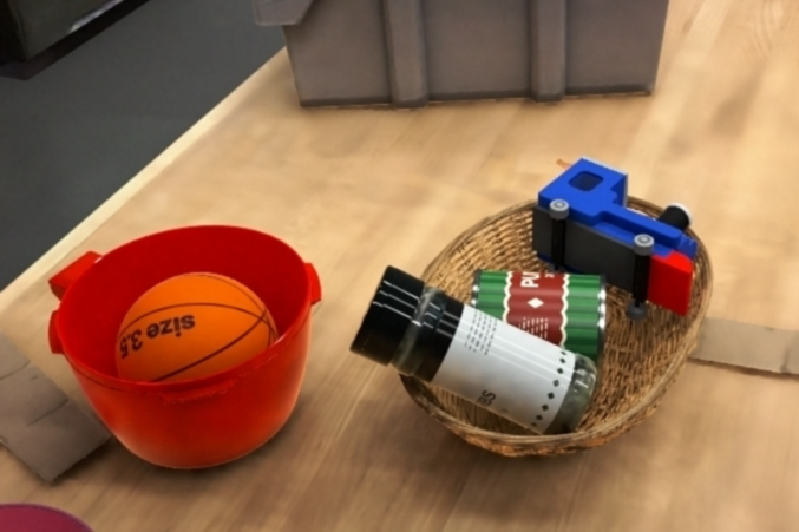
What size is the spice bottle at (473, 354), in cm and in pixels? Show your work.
Real size ≈ 9.9 cm
Edges: (408, 325), (587, 406)
Apparent size = √((587 − 408)² + (406 − 325)²) = 196 px
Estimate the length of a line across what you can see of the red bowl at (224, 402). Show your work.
Real size ≈ 13.5 cm
Edges: (49, 346), (308, 346)
Apparent size = 308 − 49 = 259 px
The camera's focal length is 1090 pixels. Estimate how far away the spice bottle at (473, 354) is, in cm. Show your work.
Depth = focal length × real size ÷ apparent size = 1090 × 9.9 ÷ 196 = 55.1 cm
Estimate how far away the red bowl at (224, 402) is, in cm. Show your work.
Depth = focal length × real size ÷ apparent size = 1090 × 13.5 ÷ 259 = 56.8 cm
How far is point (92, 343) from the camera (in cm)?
62.5
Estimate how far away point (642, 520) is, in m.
0.561
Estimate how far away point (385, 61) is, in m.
0.908
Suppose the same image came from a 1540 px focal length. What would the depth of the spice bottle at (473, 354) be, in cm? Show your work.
Depth = focal length × real size ÷ apparent size = 1540 × 9.9 ÷ 196 = 77.8 cm
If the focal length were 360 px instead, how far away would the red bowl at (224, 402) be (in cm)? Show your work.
Depth = focal length × real size ÷ apparent size = 360 × 13.5 ÷ 259 = 18.8 cm
